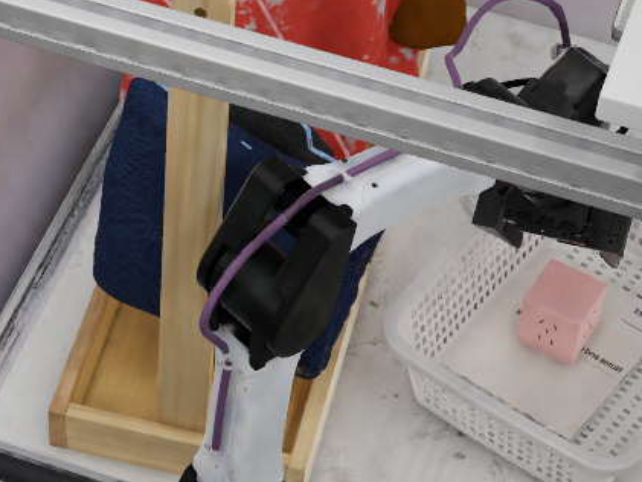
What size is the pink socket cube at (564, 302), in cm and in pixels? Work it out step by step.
Physical size ≈ 8.4 cm
Endpoints: (542, 352), (579, 270)
Size in the image = √((579 - 542)² + (352 - 270)²) = 90 px
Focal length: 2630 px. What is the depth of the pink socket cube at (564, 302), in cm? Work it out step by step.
Distance = focal length × physical size / size in the image = 2630 × 8.4 / 90 = 245.5 cm
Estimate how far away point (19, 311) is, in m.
2.551
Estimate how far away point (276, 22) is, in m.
2.390
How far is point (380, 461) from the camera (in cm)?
238.6
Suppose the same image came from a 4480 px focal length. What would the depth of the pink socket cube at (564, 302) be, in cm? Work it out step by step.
Distance = focal length × physical size / size in the image = 4480 × 8.4 / 90 = 418.1 cm
